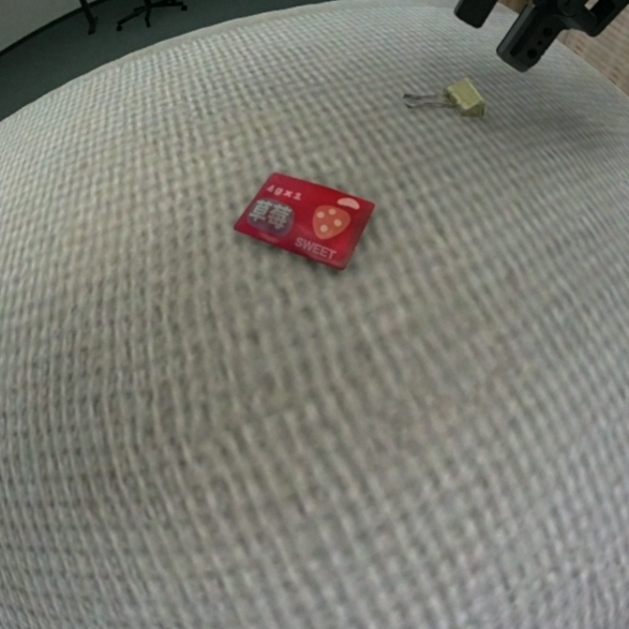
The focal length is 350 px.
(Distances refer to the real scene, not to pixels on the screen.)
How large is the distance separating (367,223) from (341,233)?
0.01 m

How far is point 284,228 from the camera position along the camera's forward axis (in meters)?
0.15

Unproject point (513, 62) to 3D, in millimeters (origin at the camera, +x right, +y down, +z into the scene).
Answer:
(114, -133, 139)

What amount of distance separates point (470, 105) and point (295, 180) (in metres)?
0.14

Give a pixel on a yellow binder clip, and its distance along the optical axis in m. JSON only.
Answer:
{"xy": [469, 107], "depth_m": 0.192}

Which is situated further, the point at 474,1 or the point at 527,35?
the point at 474,1

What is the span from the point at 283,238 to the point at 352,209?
3.4cm

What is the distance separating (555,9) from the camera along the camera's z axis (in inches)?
3.81

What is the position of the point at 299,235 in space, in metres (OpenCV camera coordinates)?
(-0.006, -0.034, 0.149)

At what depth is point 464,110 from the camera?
194 mm

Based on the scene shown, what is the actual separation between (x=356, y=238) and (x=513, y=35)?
143 millimetres

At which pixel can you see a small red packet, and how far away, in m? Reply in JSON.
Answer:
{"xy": [330, 215], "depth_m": 0.150}

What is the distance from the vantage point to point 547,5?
98 mm

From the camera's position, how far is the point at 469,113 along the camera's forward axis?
0.20 meters

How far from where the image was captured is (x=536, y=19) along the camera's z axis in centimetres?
11.0

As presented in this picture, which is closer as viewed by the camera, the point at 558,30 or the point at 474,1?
the point at 558,30

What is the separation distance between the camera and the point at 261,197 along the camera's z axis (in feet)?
0.53

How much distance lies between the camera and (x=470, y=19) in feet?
0.54
